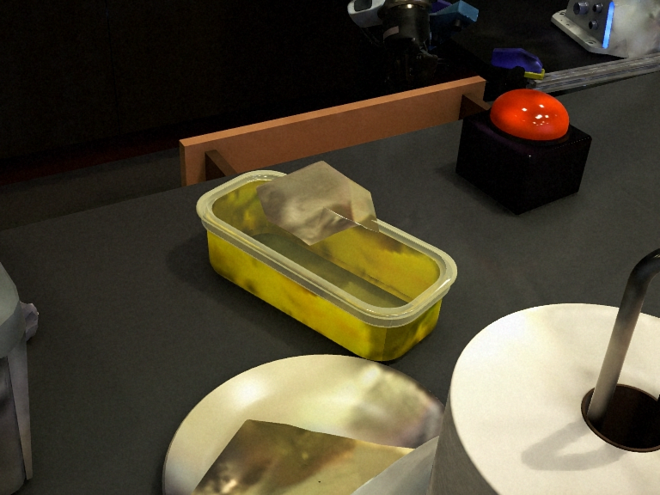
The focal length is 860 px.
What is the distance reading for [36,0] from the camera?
2.27 metres

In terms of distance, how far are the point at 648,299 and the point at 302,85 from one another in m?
2.15

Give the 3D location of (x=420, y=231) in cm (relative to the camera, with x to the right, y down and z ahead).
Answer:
(9.5, -1.7, 89.5)

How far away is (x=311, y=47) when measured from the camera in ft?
9.16

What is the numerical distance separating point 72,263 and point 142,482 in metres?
0.28

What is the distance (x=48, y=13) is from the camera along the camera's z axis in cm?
230.6

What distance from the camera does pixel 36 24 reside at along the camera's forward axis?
230.6 cm

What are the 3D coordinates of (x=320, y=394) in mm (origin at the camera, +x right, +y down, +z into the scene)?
(-8, 117, 686)

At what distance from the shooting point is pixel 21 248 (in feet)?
2.74

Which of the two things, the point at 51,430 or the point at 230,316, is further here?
the point at 230,316

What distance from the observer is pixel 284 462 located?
61.1 cm

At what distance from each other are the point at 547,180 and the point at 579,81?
544mm

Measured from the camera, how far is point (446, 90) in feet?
4.23

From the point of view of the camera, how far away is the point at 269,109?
9.700 feet

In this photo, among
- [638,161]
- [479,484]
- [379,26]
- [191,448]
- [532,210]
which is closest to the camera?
[479,484]

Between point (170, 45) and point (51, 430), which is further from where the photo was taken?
point (170, 45)

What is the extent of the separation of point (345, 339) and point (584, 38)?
39.61 inches
